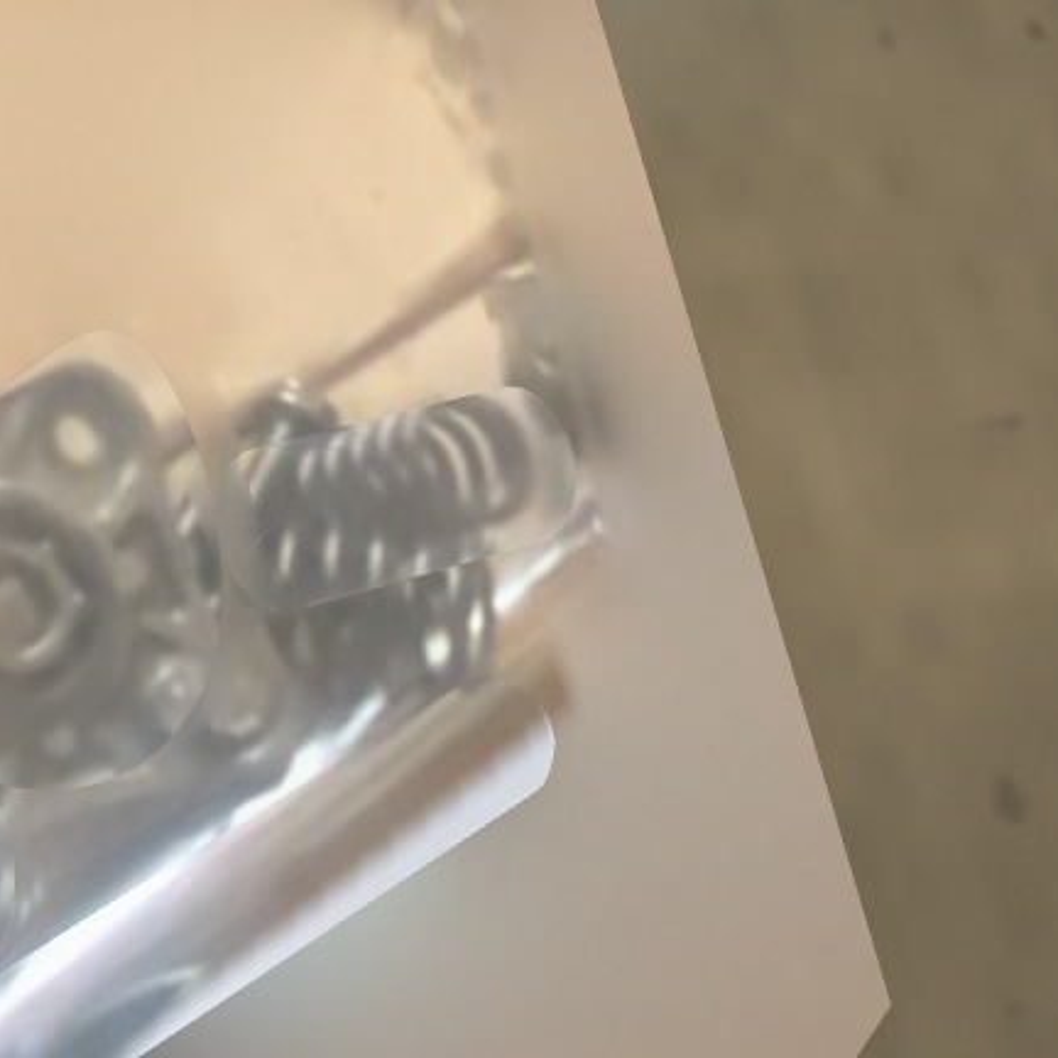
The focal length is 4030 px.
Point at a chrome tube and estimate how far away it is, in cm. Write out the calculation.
Pixel: (277, 882)
Opposite edges: (187, 855), (261, 974)
Size in pixels = √((261 - 187)² + (974 - 855)²) = 140 px
Actual size ≈ 1.9 cm
Depth = focal length × actual size / size in pixels = 4030 × 1.9 / 140 = 54.7 cm
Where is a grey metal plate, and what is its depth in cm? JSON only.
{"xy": [11, 647], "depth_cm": 54.7}
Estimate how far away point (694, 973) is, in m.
0.61
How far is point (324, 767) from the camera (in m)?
0.58
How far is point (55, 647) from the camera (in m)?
0.55
